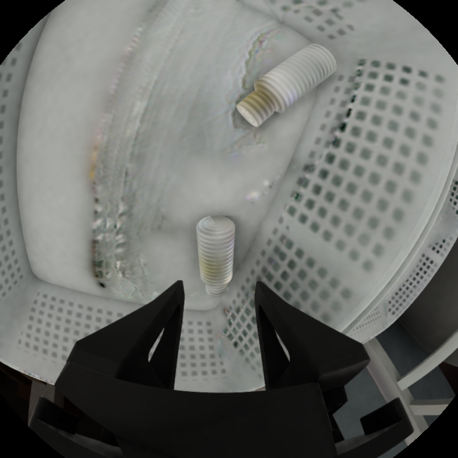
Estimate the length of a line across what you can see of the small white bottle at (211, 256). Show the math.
Physical size: about 2.7 cm
Edge pixels: (198, 256), (233, 256)
Size in the image = 233 - 198 = 35 px
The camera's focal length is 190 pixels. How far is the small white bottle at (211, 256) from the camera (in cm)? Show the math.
Distance from the camera = focal length * physical size / size in the image = 190 * 2.7 / 35 = 14.7 cm
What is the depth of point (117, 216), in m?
0.13
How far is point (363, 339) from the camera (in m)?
0.24
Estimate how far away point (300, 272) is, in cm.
13.7
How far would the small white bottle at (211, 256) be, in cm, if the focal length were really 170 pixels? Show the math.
Distance from the camera = focal length * physical size / size in the image = 170 * 2.7 / 35 = 13.1 cm
